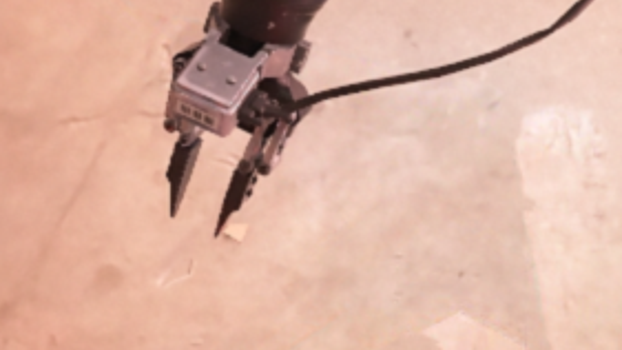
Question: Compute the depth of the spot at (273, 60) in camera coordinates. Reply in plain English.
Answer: The distance between the lens and the spot at (273, 60) is 825 millimetres.

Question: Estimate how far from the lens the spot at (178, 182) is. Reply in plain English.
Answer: The range from the camera to the spot at (178, 182) is 903 millimetres.

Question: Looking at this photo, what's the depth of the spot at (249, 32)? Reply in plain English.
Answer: Looking through the camera, the spot at (249, 32) is about 823 millimetres away.

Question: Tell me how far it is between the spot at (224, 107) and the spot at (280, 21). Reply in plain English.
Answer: The spot at (224, 107) and the spot at (280, 21) are 66 millimetres apart.

